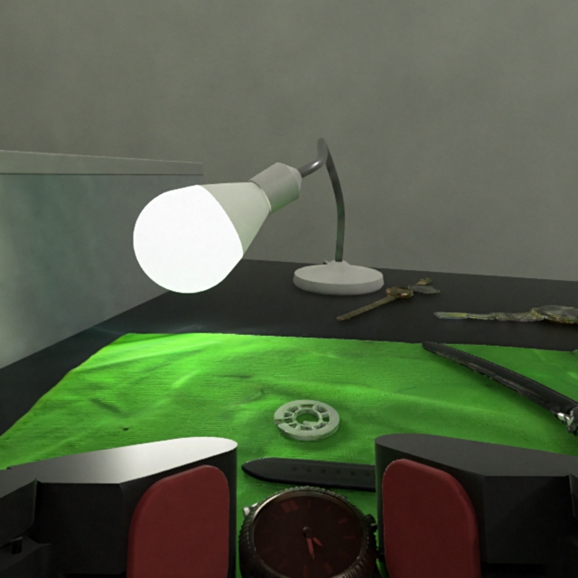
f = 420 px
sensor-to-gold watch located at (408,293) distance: 48.9 cm
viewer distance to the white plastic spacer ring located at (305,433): 22.6 cm
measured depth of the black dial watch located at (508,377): 28.0 cm
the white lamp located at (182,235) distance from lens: 31.2 cm
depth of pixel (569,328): 40.0 cm
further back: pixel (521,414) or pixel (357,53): pixel (357,53)
